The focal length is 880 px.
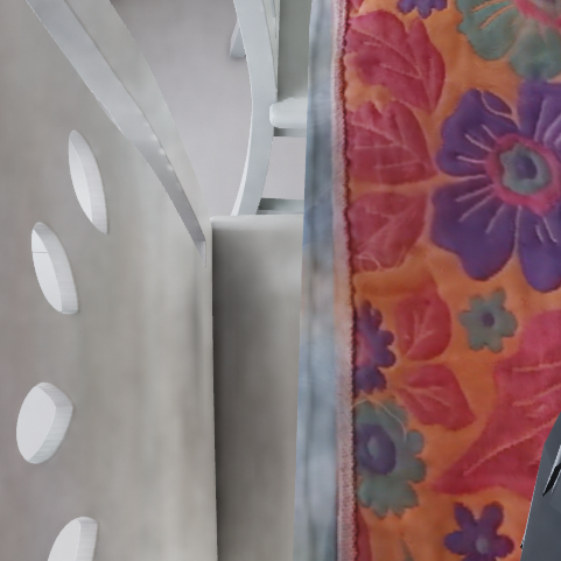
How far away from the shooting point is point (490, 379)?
424 mm

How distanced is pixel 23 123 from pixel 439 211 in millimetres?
209

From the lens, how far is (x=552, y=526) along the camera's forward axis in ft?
0.34

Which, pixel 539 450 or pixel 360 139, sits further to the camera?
pixel 360 139

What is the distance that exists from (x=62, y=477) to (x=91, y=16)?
22.5cm

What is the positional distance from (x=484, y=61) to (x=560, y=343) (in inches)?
6.29

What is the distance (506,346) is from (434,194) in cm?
8.6

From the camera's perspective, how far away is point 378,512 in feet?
1.32

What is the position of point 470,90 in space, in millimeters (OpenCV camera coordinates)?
(102, -102, 475)

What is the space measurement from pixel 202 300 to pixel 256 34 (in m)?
0.23

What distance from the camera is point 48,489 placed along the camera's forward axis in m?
0.36

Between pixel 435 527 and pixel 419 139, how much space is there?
0.643 ft

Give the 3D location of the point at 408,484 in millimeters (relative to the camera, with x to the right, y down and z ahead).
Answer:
(59, 93, 408)

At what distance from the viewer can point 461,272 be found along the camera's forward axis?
1.447 feet

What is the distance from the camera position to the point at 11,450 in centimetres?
33.7

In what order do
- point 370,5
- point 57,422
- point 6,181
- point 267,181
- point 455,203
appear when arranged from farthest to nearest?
point 267,181, point 370,5, point 455,203, point 57,422, point 6,181

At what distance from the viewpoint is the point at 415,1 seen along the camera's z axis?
0.49 m

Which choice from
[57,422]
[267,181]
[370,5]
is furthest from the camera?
[267,181]

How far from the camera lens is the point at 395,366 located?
424 millimetres

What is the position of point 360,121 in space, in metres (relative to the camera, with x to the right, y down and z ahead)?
(0.043, -0.084, 0.468)

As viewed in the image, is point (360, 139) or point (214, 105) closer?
point (360, 139)

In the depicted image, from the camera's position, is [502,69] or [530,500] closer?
[530,500]

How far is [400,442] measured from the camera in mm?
413
